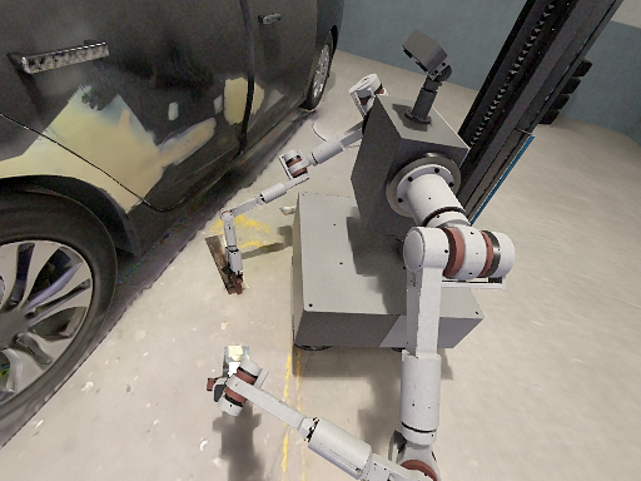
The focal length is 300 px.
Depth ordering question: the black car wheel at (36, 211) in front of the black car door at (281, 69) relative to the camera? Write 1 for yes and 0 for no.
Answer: 1
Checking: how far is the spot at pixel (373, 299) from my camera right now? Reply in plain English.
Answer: About 89.1 cm.
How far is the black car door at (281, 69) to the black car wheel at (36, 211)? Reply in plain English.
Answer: It's about 135.2 cm.
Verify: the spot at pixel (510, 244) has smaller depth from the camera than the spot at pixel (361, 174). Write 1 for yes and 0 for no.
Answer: 1
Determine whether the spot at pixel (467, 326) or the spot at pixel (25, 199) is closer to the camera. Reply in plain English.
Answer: Pretty sure it's the spot at pixel (25, 199).
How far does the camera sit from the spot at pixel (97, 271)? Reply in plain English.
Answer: About 92.0 cm.
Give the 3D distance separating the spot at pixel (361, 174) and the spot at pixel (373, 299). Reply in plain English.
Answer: About 37.3 cm.
